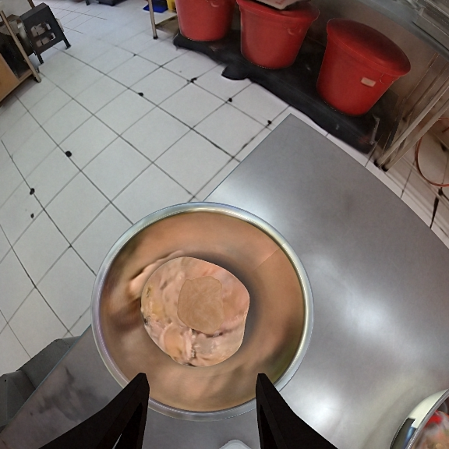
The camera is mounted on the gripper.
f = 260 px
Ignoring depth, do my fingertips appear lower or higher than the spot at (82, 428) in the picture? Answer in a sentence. In the picture, the fingertips appear higher than the spot at (82, 428).
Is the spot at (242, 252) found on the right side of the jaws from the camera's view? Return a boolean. True
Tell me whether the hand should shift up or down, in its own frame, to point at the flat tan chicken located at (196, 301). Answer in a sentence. To aim directly at the flat tan chicken located at (196, 301), the end effector must shift, in its own frame, down.
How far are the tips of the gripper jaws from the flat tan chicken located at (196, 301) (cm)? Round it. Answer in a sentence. The flat tan chicken located at (196, 301) is located 11cm from the end effector's fingertips.
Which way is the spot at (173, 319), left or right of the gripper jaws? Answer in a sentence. From the hand's current position, the spot at (173, 319) is to the left.
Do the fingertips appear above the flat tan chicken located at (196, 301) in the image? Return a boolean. False.
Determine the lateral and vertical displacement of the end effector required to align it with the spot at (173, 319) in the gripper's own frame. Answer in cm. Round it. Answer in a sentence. The sideways and vertical offset from the gripper's axis to the spot at (173, 319) is 3cm left and 5cm down.
